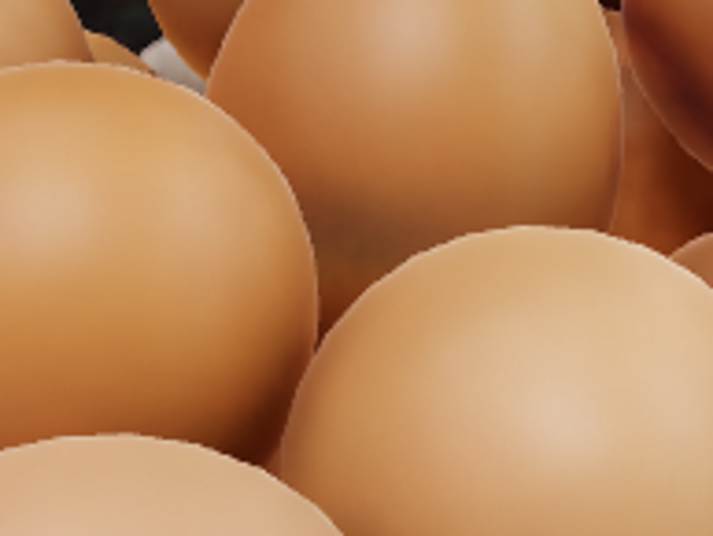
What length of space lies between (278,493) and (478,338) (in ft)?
0.065

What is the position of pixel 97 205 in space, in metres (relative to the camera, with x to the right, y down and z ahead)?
(-0.020, -0.005, 0.151)

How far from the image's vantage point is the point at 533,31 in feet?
0.604

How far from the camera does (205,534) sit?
0.410 ft

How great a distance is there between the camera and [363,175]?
0.181m

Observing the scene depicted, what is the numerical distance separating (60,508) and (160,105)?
1.77 inches

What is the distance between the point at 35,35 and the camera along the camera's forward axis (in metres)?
0.205

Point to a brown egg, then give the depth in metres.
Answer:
(467, 393), 0.139 metres

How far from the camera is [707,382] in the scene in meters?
0.141

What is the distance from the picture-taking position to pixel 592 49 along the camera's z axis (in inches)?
7.47

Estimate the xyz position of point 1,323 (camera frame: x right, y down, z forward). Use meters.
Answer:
(-0.027, 0.004, 0.148)

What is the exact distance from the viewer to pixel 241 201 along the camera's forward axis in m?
0.157

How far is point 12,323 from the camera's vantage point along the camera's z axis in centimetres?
14.8
